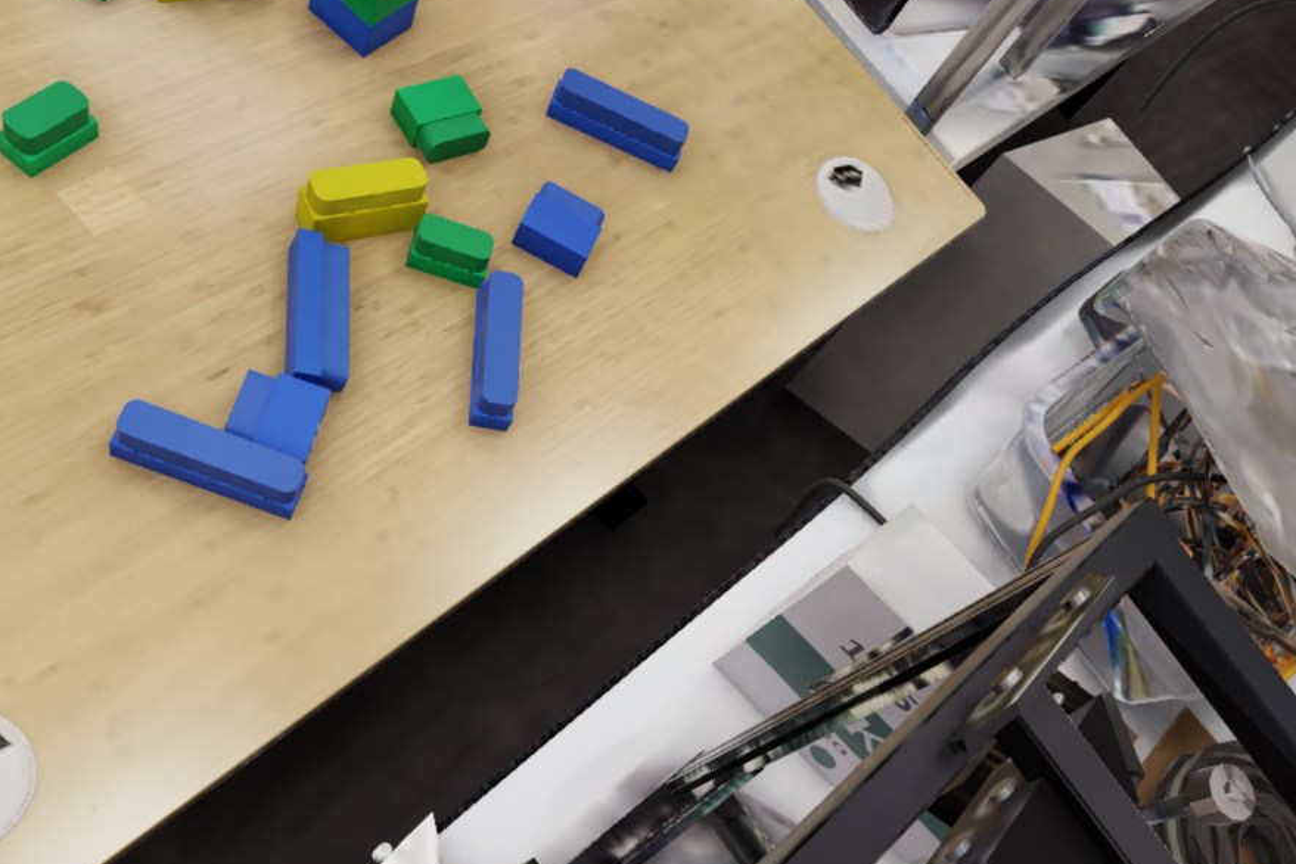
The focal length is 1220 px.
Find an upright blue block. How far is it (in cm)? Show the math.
Position in the image: (499, 395)
Endpoints: (491, 429), (502, 271)
Apparent span = √((502 − 491)² + (429 − 271)²) = 158 px
True span ≈ 13.1 cm
Distance from the camera = focal length × true span / apparent span = 1220 × 13.1 / 158 = 101.2 cm
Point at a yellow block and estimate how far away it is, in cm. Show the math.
Position in the image: (354, 201)
Endpoints: (295, 211), (424, 193)
Apparent span = √((424 − 295)² + (211 − 193)²) = 130 px
True span ≈ 10.1 cm
Distance from the camera = focal length × true span / apparent span = 1220 × 10.1 / 130 = 94.8 cm
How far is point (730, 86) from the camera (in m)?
1.240
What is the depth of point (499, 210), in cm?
106.5
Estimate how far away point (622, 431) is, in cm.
103.0
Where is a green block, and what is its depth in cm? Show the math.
Position in the image: (456, 117)
Endpoints: (401, 130), (481, 108)
Apparent span = √((481 − 401)² + (130 − 108)²) = 83 px
True span ≈ 7.1 cm
Distance from the camera = focal length × true span / apparent span = 1220 × 7.1 / 83 = 104.4 cm
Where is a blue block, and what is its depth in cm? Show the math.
Position in the image: (575, 99)
Endpoints: (554, 89), (680, 147)
Apparent span = √((680 − 554)² + (147 − 89)²) = 139 px
True span ≈ 12.5 cm
Distance from the camera = focal length × true span / apparent span = 1220 × 12.5 / 139 = 109.7 cm
